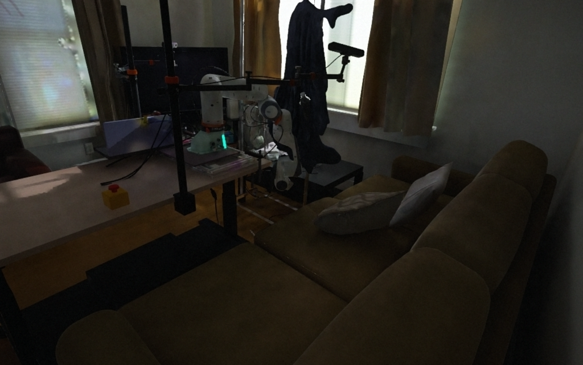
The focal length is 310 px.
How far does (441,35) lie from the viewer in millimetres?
2053

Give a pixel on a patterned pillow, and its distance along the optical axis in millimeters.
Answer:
(350, 222), 1279 millimeters

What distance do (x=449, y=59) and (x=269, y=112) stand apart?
142.6 cm

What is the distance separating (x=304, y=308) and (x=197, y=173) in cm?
81.4

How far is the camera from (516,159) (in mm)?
1498

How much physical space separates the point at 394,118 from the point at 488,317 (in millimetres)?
1847

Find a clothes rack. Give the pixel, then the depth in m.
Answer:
(241, 75), 2.284 m

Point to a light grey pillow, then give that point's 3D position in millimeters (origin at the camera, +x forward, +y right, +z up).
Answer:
[414,209], at (1515, 604, -130)

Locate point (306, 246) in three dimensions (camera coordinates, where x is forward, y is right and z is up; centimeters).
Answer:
(142.7, 7.0, -29.3)

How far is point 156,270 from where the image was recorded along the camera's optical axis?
159.4 cm

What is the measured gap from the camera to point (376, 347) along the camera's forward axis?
0.52 metres

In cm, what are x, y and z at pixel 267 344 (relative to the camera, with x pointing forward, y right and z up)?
(97.1, -7.6, -50.7)

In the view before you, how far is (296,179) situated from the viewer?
2.24m

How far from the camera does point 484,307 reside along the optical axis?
26.79 inches

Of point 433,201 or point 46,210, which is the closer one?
point 46,210

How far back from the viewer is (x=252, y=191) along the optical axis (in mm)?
2754

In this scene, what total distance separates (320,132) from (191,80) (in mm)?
1910

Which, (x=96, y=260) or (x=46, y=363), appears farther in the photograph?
(x=96, y=260)

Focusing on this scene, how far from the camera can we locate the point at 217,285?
1.19 metres

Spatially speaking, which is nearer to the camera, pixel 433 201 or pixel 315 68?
pixel 433 201
